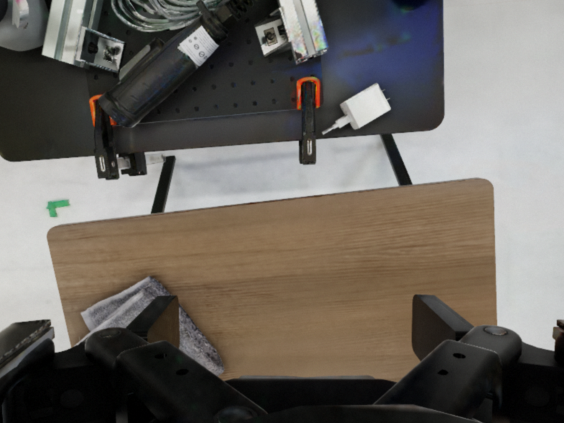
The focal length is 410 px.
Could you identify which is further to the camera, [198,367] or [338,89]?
[338,89]

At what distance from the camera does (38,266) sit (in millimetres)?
1336

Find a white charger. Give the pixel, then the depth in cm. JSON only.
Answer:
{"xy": [358, 105], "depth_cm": 50.5}

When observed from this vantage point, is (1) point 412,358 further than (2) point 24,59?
Yes

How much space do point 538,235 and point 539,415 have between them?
1396 mm

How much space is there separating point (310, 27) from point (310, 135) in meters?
0.122

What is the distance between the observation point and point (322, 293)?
58.8 cm

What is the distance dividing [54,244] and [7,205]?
2.985 ft

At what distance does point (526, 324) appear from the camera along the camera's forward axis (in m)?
1.339

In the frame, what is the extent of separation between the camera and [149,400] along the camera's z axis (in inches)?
2.89

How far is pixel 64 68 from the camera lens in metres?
0.535

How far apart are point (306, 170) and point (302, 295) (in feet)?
2.359

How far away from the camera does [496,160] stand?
124.6 cm

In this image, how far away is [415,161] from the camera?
1.252 metres

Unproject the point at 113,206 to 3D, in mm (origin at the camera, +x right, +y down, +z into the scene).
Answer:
(-535, -16, 1295)

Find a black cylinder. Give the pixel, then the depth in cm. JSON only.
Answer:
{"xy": [120, 104], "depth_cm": 48.4}

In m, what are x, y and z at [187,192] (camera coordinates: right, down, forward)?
(-0.298, -0.061, 1.282)

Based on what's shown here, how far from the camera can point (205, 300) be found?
593mm

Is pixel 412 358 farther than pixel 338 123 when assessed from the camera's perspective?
Yes
